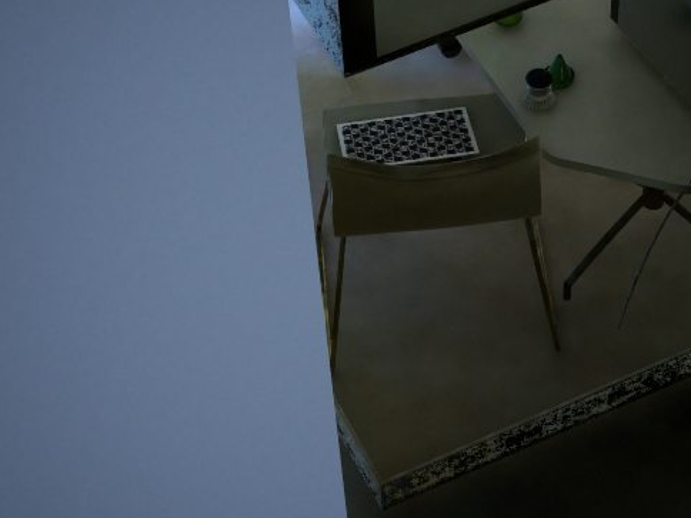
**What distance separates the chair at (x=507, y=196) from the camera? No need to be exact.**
4.1 meters

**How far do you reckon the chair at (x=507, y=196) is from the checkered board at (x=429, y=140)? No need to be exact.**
0.3 meters

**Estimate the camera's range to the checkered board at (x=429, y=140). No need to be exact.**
4.3 meters

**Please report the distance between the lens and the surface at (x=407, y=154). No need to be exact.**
4.3 meters

